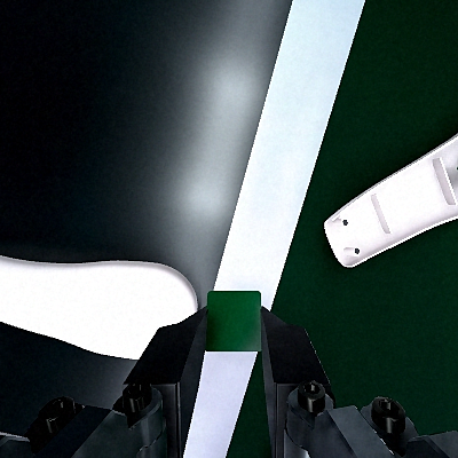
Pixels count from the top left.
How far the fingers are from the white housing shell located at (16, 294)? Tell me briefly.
I estimate 129 mm.
